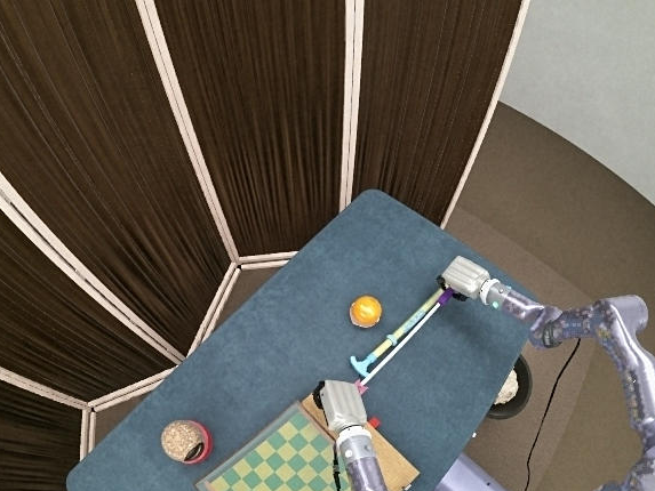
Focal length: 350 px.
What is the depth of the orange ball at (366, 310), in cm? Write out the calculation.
Real size ≈ 7.6 cm
Opposite edges: (352, 310), (381, 310)
Size in the image = 381 − 352 = 29 px
Depth = focal length × real size ÷ size in the image = 350 × 7.6 ÷ 29 = 91.7 cm
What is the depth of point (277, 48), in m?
0.838
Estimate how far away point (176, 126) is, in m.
1.013
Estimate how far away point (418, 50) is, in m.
0.873
